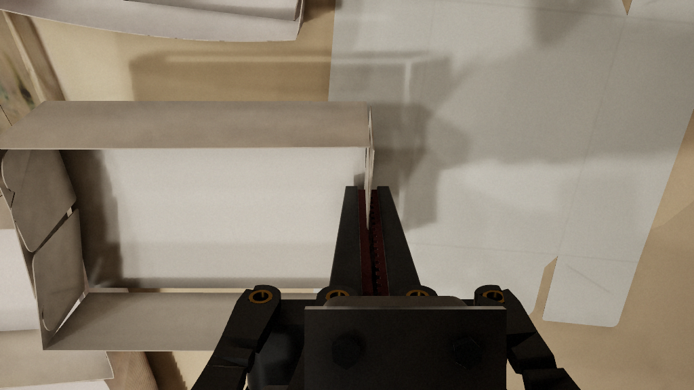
Which is the more distant of the spot at pixel [543, 179] and the spot at pixel [99, 225]? Reply in plain English. -> The spot at pixel [543, 179], by depth.
So which is further, the spot at pixel [333, 366] or the spot at pixel [417, 147]? Reply in plain English. -> The spot at pixel [417, 147].
I'd like to know which is nearer the camera: the spot at pixel [557, 202] or the spot at pixel [75, 274]. Reply in plain English. -> Closer: the spot at pixel [75, 274]
camera to the spot at pixel [8, 358] distance pls
Reply in plain English. -> About 30 centimetres from the camera.
How far are the spot at pixel [333, 366] and the spot at pixel [75, 274] from each other? Reply in plain English. -> Best guess: 20 centimetres.
